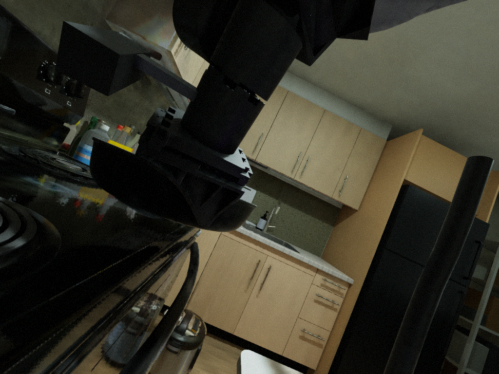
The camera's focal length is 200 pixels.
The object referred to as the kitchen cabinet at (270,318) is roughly 0.64 metres long.
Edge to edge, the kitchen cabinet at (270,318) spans 0.41 metres.
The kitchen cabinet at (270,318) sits 1.50 metres from the camera.
